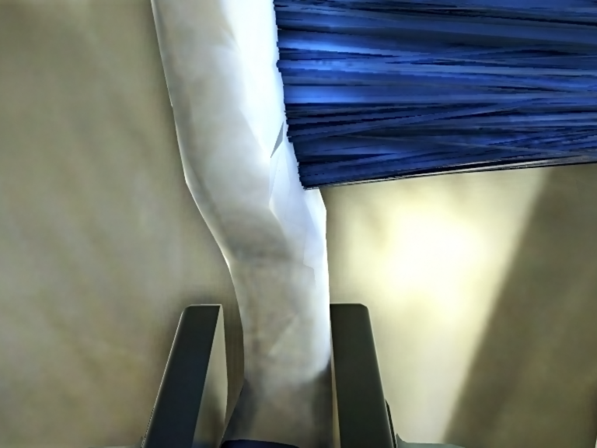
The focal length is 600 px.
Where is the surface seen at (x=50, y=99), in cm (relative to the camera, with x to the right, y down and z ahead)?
(-3.8, -1.9, 9.2)

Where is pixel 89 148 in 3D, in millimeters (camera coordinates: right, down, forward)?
(-33, -12, 95)

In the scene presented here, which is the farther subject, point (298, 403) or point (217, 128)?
point (298, 403)

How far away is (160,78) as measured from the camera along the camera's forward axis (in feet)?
0.30

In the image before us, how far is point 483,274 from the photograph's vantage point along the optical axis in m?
0.11

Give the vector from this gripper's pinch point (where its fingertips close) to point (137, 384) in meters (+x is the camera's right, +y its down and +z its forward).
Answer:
(-0.026, 0.008, 0.009)

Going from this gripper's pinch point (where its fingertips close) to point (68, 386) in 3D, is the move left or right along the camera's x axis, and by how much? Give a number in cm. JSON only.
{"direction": "left", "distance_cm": 3.9}

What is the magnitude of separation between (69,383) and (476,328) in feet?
0.26

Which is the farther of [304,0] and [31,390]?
[31,390]

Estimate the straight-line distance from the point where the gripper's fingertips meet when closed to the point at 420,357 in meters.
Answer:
0.03

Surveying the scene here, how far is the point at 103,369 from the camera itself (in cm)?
11.0

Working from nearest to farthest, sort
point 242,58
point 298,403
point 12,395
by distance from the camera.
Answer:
point 242,58, point 298,403, point 12,395

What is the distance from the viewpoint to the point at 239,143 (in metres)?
0.06

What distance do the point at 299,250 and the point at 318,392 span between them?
1.04 inches

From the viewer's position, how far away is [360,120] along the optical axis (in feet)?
0.22

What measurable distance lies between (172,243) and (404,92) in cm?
5.2

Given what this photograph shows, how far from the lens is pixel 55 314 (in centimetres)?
10.5

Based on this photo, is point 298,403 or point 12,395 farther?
point 12,395

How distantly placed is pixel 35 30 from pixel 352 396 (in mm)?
69

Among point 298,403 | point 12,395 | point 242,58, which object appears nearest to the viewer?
point 242,58

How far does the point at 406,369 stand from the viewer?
0.12 metres

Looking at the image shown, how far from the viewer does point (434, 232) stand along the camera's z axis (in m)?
0.11

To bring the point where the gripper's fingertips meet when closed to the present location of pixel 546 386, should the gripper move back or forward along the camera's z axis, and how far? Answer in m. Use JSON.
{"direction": "forward", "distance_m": 0.021}

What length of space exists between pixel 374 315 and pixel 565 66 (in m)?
0.06

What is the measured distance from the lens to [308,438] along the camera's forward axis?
86 mm

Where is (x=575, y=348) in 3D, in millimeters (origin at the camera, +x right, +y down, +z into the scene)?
(56, 25, 122)

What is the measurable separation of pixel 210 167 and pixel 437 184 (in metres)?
0.06
